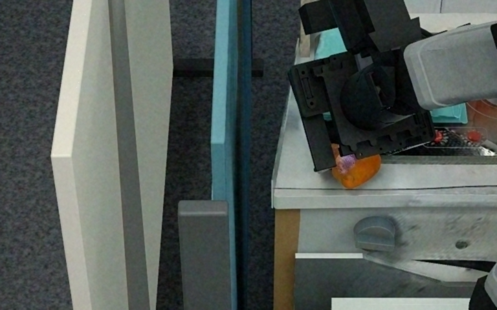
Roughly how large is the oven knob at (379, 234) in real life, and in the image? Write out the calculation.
True size: about 4.1 cm
Edge pixels: (354, 234), (394, 234)
Apparent size = 394 - 354 = 40 px
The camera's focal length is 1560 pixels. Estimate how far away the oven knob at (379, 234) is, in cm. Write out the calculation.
Distance = focal length * true size / apparent size = 1560 * 4.1 / 40 = 159.9 cm
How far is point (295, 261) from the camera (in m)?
1.605
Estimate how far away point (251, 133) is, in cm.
250.5
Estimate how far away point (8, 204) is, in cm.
240.2
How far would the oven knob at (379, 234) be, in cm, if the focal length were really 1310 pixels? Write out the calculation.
Distance = focal length * true size / apparent size = 1310 * 4.1 / 40 = 134.3 cm
